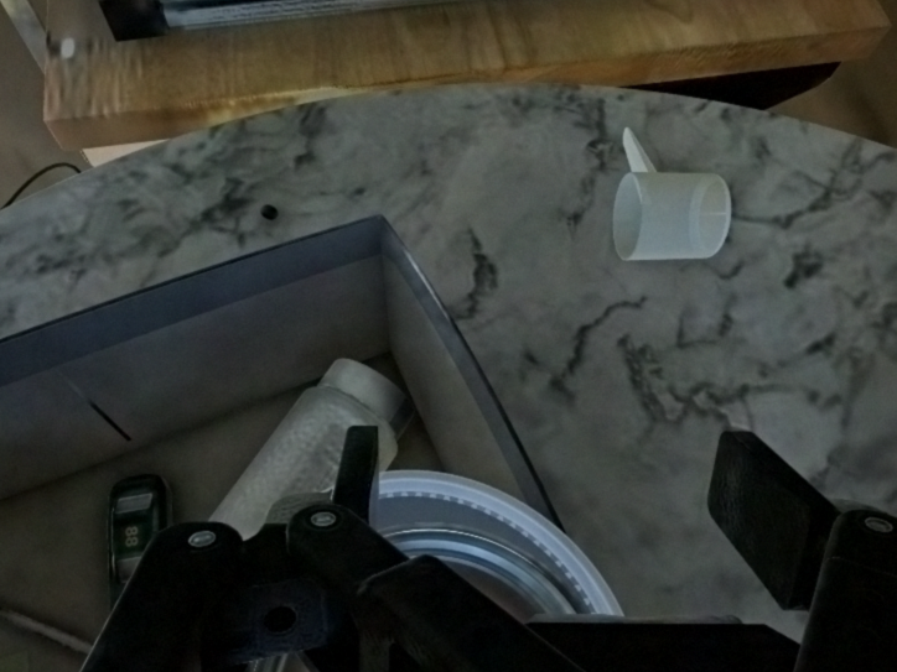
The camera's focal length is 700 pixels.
Input: left shift needed to align gripper with the plastic measuring scoop?
A. No
B. Yes
Output: A.
Input: left shift needed to align gripper with point (71,109)?
A. Yes
B. No
Output: A.
Input: left shift needed to align gripper with point (124,321)?
A. No
B. Yes
Output: B.
Input: left shift needed to align gripper with point (112,425)?
A. Yes
B. No
Output: A.
